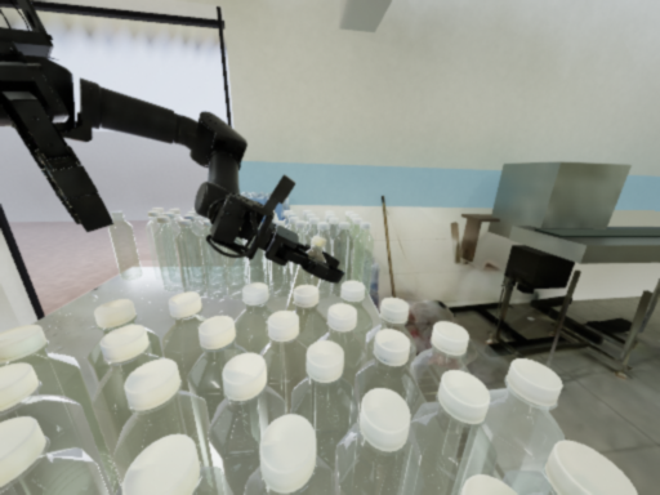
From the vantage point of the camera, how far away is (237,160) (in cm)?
64.6

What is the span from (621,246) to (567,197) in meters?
0.42

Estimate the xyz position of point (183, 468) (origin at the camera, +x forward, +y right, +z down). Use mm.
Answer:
(113, -69, 104)

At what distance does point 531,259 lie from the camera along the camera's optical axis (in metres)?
1.48

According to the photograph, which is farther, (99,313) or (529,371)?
(99,313)

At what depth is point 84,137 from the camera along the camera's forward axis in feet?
1.66

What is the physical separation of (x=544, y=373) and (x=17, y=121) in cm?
51.8

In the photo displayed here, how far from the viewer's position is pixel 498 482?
0.11m

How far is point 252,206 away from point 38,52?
0.28 meters

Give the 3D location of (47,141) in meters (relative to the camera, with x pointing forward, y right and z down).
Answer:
(0.239, -0.281, -0.105)

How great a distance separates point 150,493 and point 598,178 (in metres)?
2.25

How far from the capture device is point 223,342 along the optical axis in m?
0.21

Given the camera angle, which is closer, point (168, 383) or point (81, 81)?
point (168, 383)

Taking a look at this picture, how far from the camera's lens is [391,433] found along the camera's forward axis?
5.19 inches

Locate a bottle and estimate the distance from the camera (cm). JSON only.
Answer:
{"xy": [362, 250], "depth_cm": 66.9}

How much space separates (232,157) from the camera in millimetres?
630

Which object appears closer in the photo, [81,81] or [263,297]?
[263,297]

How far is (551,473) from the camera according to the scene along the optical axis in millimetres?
124
